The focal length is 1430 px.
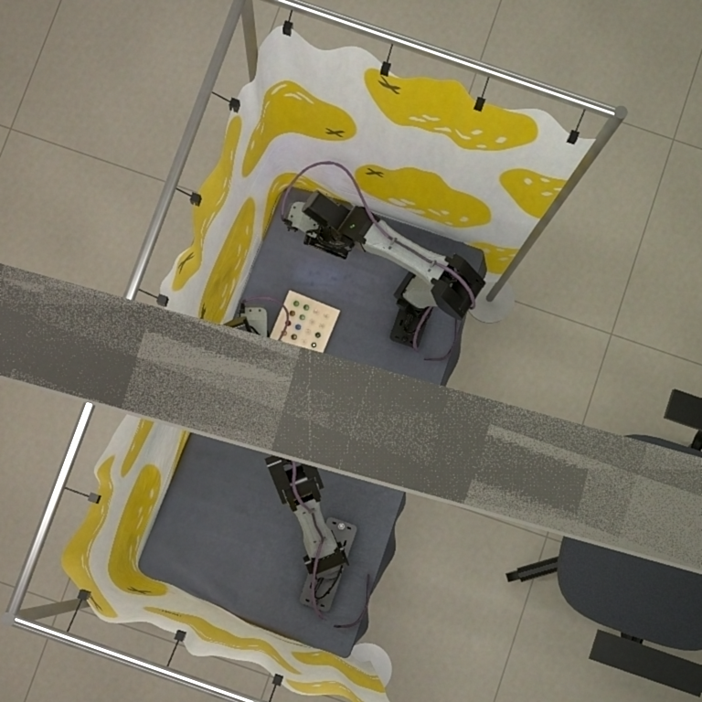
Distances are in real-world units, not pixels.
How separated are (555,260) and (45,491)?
1564 millimetres

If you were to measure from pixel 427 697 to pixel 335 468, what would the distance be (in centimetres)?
271.7

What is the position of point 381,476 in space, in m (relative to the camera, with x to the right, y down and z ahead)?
(0.028, 0.115, 1.313)

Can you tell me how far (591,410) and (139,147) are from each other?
1.480 metres

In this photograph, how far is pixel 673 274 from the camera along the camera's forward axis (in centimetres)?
407.3

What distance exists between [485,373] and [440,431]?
271.4 centimetres

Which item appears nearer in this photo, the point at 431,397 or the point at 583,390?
the point at 431,397

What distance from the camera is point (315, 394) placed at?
4.338 feet

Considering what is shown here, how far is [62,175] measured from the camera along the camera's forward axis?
13.329ft

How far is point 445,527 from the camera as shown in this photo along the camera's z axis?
3.955 m

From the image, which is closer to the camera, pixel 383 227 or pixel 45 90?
pixel 383 227

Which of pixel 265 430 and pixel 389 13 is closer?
pixel 265 430

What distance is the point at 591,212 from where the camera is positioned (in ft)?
13.425

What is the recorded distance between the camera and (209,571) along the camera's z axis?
3190 millimetres

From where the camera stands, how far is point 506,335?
158.87 inches

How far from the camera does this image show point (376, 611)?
12.853 feet

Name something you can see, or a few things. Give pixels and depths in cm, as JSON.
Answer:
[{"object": "light wood board", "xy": [319, 312], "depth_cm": 327.2}]

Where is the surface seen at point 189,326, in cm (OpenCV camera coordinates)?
(-15.6, -2.3, 138.5)
